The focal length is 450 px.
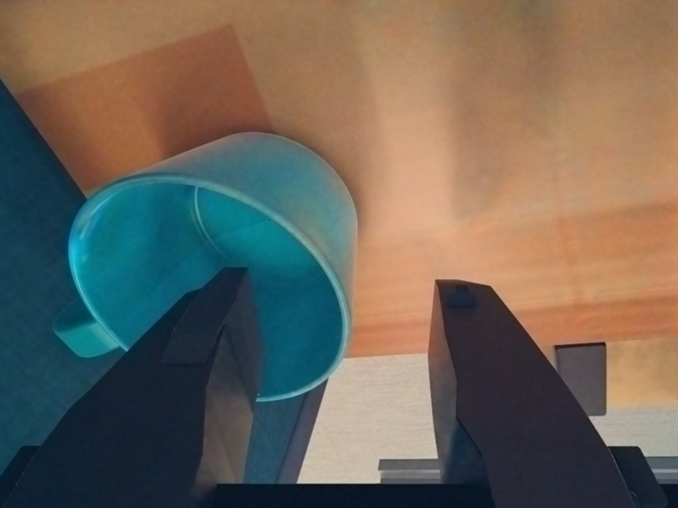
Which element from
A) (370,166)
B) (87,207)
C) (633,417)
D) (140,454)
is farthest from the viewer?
(633,417)

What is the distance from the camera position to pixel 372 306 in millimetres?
139

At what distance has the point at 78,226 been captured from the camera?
9.0cm

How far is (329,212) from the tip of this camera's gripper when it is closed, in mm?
22

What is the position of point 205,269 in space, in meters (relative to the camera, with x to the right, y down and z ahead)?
(-0.038, 0.005, 0.132)

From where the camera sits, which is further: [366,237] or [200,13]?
[366,237]

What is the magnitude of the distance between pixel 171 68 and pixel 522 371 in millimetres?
102

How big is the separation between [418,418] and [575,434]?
3.362 feet

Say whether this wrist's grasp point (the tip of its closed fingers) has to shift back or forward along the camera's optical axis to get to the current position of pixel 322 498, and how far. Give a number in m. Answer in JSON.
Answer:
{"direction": "back", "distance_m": 0.034}

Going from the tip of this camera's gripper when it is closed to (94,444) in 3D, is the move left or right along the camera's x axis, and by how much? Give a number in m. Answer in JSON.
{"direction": "left", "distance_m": 0.030}

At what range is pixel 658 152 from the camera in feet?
0.310

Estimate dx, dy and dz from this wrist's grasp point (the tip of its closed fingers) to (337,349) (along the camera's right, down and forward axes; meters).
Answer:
(-0.001, 0.008, 0.005)

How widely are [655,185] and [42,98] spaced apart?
0.155m

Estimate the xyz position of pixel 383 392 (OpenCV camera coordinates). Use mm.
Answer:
(99, 305, 978)

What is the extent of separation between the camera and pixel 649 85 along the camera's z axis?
0.088 meters

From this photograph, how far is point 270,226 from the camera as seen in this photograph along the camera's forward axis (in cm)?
12.6

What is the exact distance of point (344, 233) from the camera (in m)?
0.097

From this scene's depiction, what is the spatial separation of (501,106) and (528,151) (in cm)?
1.3

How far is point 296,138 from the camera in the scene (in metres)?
0.113

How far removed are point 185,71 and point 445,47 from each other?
61 millimetres

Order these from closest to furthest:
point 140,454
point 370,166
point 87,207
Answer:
point 140,454, point 87,207, point 370,166

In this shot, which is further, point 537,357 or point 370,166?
point 370,166

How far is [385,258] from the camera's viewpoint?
127mm

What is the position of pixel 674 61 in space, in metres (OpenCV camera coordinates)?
(0.067, -0.039, 0.085)

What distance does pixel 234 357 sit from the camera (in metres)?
0.077

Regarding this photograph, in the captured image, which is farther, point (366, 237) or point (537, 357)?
point (366, 237)
